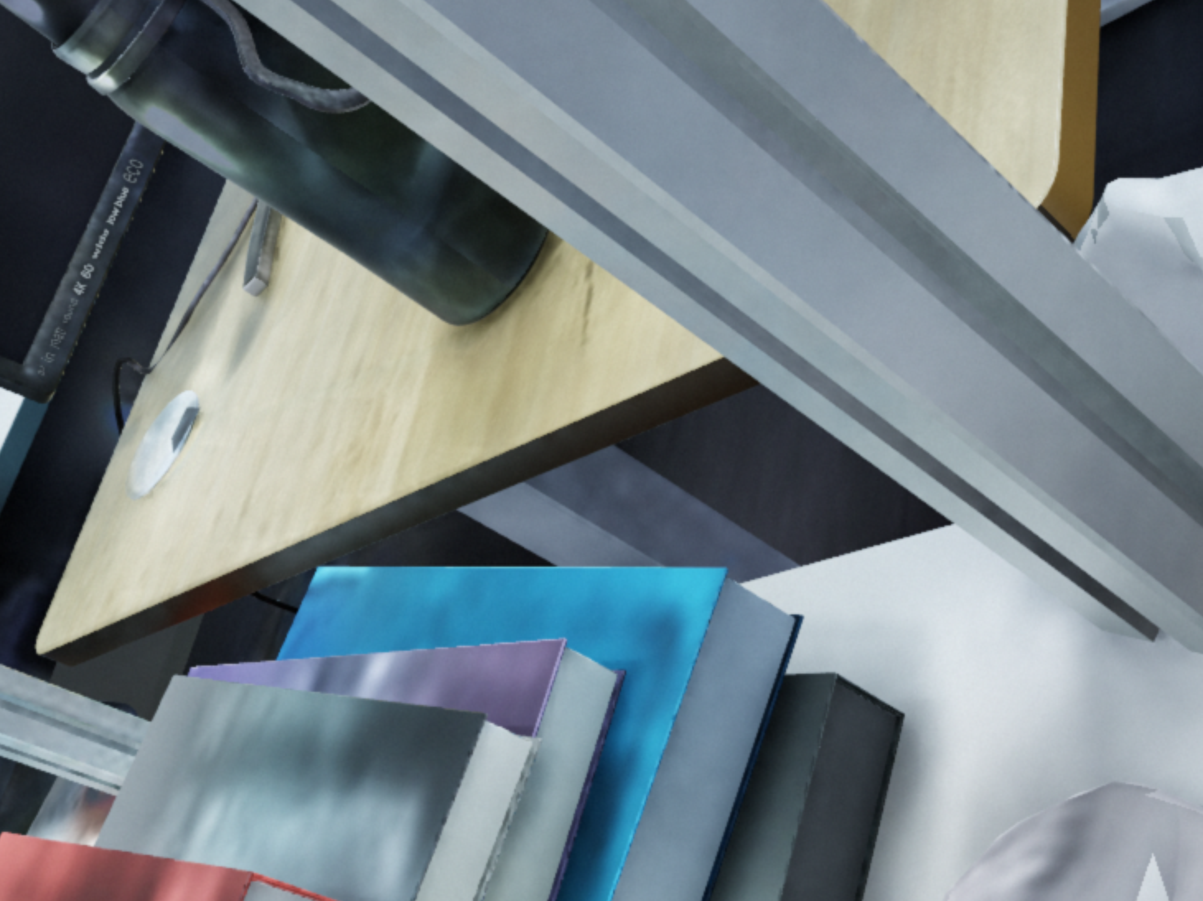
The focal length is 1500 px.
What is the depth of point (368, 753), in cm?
45.2
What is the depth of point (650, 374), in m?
0.580
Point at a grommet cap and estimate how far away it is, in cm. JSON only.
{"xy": [157, 450], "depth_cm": 93.8}
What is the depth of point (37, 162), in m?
0.944
